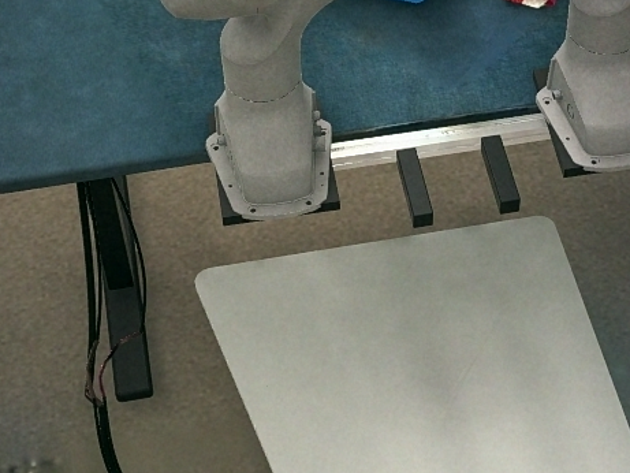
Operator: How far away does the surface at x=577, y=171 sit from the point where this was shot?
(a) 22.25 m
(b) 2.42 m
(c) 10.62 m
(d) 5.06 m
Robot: b
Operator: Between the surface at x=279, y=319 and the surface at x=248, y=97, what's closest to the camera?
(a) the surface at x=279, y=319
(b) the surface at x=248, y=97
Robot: b
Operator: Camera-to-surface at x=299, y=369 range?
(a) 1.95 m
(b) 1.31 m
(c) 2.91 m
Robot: c
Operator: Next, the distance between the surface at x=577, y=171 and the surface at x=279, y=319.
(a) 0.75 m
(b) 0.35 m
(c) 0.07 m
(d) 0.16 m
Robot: a
